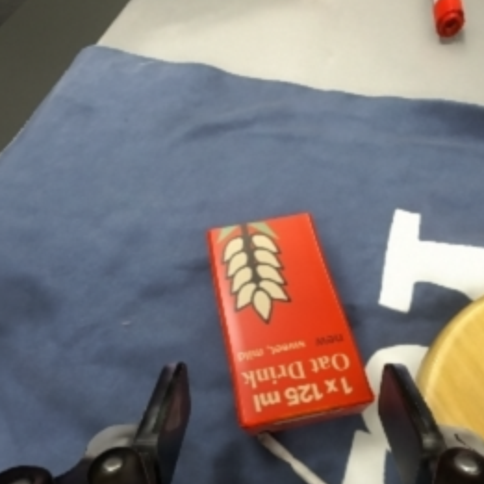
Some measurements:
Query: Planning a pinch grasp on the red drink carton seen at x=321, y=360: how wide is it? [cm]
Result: 4.7 cm.
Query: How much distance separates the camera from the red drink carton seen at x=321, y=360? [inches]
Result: 5.6 in.
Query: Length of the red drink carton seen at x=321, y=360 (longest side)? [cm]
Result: 8.7 cm.
